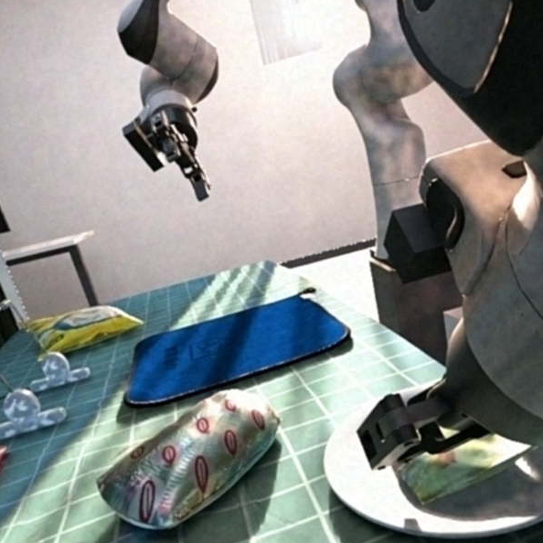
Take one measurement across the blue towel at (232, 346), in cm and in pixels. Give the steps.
Actual size ≈ 29.8 cm
Opposite edges: (128, 379), (334, 316)
Size in the image = √((334 − 128)² + (379 − 316)²) = 215 px
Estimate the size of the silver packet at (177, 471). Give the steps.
Actual size ≈ 15.0 cm
Opposite edges: (117, 514), (270, 406)
Size in the image = √((270 − 117)² + (514 − 406)²) = 187 px
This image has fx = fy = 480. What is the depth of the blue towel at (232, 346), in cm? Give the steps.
Distance from the camera = focal length × actual size / size in the image = 480 × 29.8 / 215 = 66.5 cm
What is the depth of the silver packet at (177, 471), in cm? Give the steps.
Distance from the camera = focal length × actual size / size in the image = 480 × 15.0 / 187 = 38.5 cm
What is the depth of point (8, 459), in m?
0.52
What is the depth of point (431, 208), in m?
0.21
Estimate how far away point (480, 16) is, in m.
0.12
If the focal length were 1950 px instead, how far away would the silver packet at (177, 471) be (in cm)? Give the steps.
Distance from the camera = focal length × actual size / size in the image = 1950 × 15.0 / 187 = 156.4 cm
